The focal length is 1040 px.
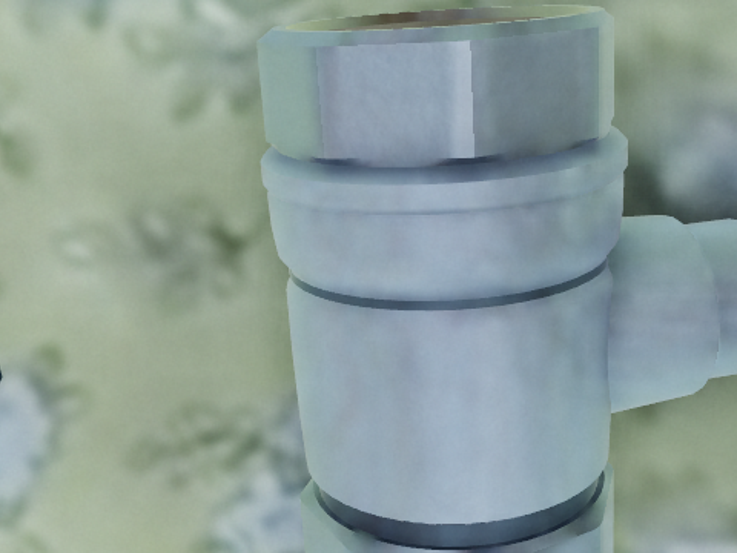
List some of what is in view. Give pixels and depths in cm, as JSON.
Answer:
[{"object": "silver ball valve", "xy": [418, 366], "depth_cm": 10.2}]

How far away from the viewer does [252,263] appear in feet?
0.45

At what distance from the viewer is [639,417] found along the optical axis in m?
0.14

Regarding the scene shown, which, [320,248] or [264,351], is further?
[264,351]

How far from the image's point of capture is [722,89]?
132 mm

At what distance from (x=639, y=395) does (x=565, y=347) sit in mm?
18

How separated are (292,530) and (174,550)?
1.7 cm

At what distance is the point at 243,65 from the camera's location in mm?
131

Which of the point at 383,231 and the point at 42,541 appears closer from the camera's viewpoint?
the point at 383,231

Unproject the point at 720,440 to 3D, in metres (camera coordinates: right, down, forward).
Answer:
(0.050, 0.023, 0.146)

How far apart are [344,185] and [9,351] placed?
6.6 centimetres

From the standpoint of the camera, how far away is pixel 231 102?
132 millimetres

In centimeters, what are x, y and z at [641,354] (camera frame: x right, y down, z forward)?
(3.0, 0.8, 11.3)

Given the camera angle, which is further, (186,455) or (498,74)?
(186,455)

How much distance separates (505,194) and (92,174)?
6.2 cm

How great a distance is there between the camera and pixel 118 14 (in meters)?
0.13

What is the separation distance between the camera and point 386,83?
96 millimetres

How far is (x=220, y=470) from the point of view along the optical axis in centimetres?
14.7
